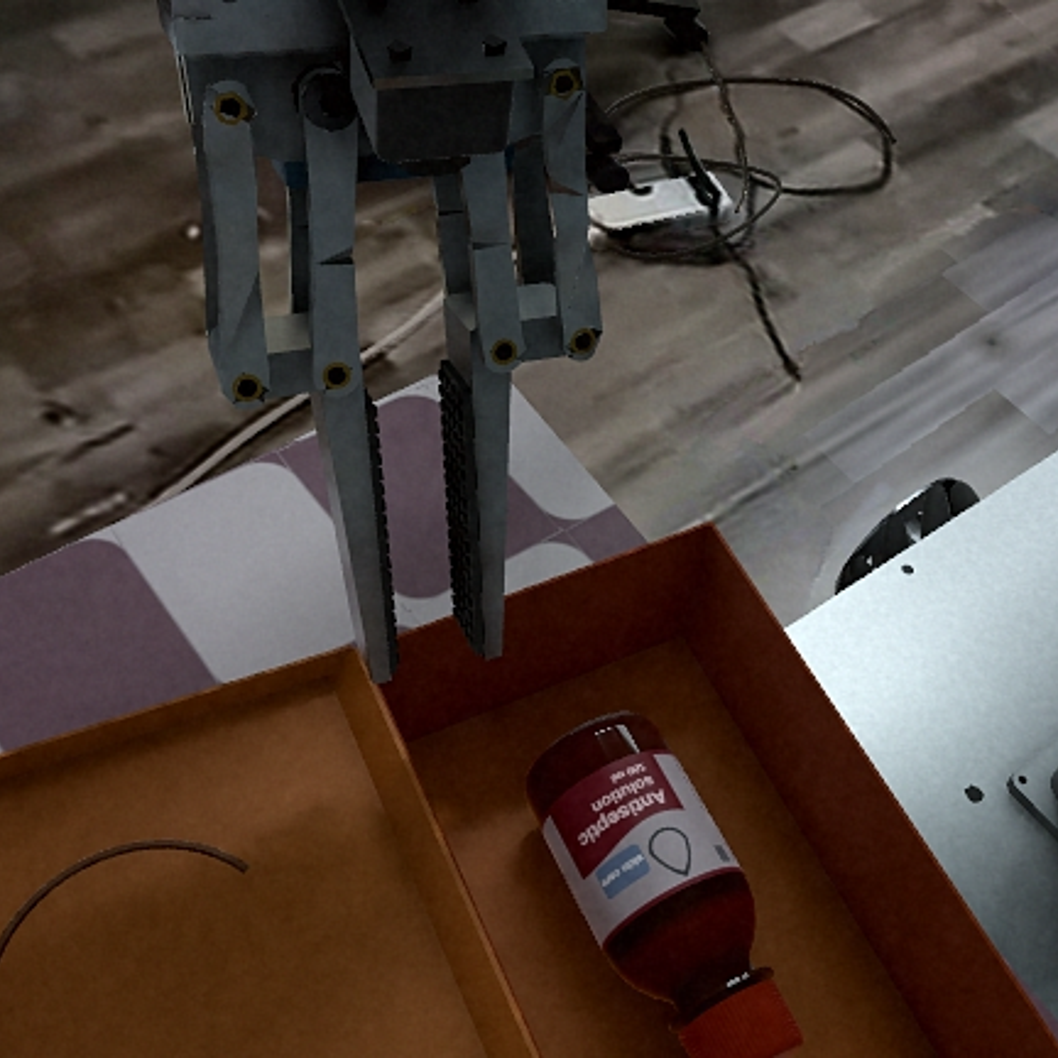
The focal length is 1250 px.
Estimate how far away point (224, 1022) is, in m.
0.298
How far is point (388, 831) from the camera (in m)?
0.333
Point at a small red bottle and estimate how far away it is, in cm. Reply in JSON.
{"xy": [650, 821], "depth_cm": 35.1}
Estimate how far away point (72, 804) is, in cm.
32.5
